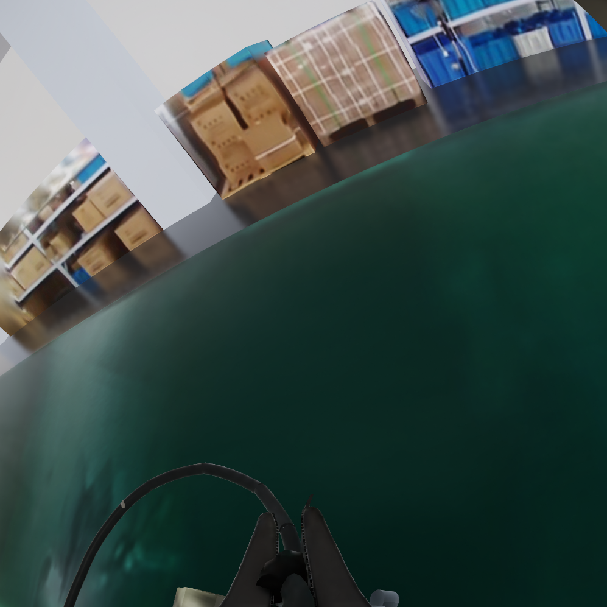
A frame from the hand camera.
(1) I need to know which of the black cord @ x=288, y=593 and the spot at x=302, y=519 is farther from the camera.
Solution: the spot at x=302, y=519
(2) I need to know which of the spot at x=259, y=543 and the spot at x=283, y=525 is farther from the camera.
Solution: the spot at x=283, y=525
(3) I need to know which of the spot at x=226, y=470 and the spot at x=263, y=549 is farther from the camera.
Solution: the spot at x=226, y=470
(4) What is the distance between the black cord @ x=288, y=593 and the spot at x=259, y=543, measured point to point?
Solution: 0.023 meters
